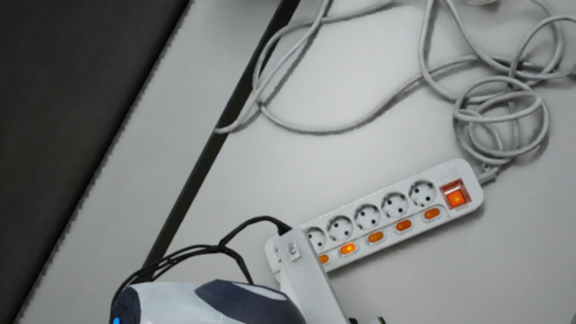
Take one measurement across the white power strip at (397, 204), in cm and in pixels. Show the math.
Real size ≈ 7.6 cm
Opposite edges: (390, 186), (411, 236)
Size in the image = √((411 - 390)² + (236 - 186)²) = 54 px
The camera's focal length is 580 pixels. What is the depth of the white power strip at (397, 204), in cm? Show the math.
Distance from the camera = focal length · real size / size in the image = 580 · 7.6 / 54 = 81.6 cm
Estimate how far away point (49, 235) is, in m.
0.92
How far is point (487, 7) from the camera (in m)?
0.87
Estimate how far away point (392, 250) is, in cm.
83.6
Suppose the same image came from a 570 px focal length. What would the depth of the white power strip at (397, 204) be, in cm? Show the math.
Distance from the camera = focal length · real size / size in the image = 570 · 7.6 / 54 = 80.2 cm
